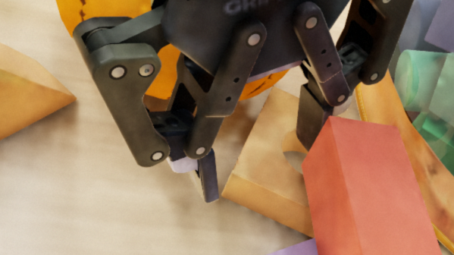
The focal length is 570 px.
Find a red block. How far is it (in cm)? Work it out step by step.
Location: (363, 199)
Opposite edges: (317, 252), (434, 230)
Size in pixels = √((434 − 317)² + (252 − 230)²) = 119 px
Real size ≈ 5.0 cm
Distance = focal length × real size / size in pixels = 570 × 5.0 / 119 = 23.9 cm
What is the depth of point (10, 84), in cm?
24.9
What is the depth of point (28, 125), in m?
0.28
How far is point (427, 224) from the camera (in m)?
0.23
